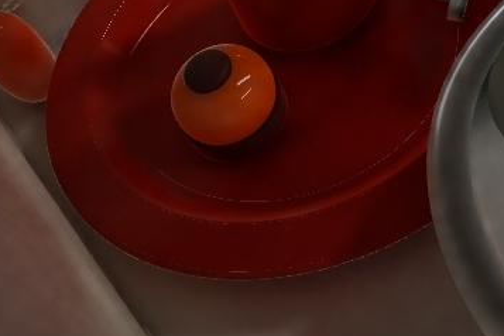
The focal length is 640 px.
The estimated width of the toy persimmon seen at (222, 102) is 5 centimetres.
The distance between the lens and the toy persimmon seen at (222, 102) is 29 centimetres.
